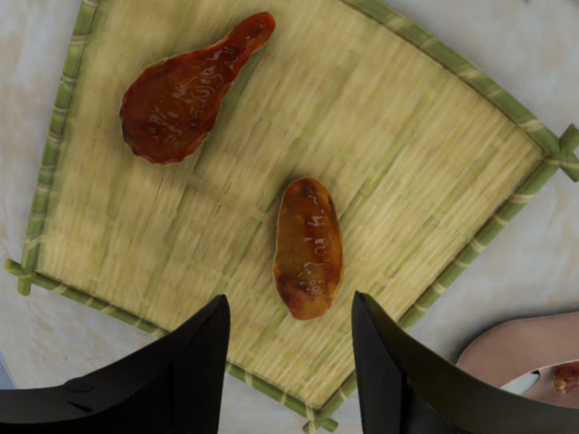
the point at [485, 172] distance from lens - 13.4cm
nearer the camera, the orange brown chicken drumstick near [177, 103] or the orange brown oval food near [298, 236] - The orange brown chicken drumstick
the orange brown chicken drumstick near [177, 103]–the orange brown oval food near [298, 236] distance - 7.0cm
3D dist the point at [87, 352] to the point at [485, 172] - 29.7cm
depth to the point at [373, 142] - 14.2cm
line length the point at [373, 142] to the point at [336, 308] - 8.9cm
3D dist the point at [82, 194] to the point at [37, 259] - 5.5cm
